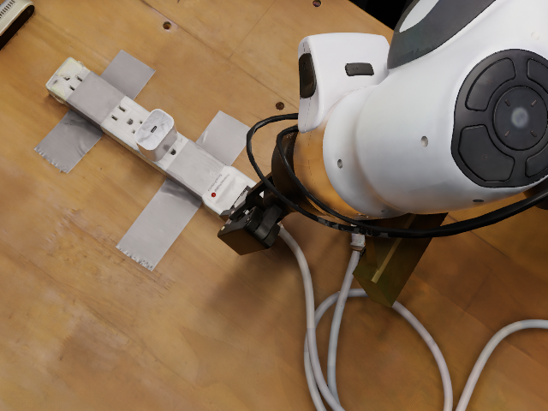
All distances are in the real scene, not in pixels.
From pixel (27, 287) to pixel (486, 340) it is 48 centimetres.
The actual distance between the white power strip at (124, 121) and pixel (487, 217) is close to 45 centimetres.
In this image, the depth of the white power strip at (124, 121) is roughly 78 centimetres.
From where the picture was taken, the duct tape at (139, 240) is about 78 centimetres away.
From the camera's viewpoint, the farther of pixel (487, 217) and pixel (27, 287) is pixel (27, 287).
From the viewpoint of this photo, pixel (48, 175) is 79 centimetres away.
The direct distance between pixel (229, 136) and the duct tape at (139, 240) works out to 15 centimetres.
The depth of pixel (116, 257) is 77 centimetres.
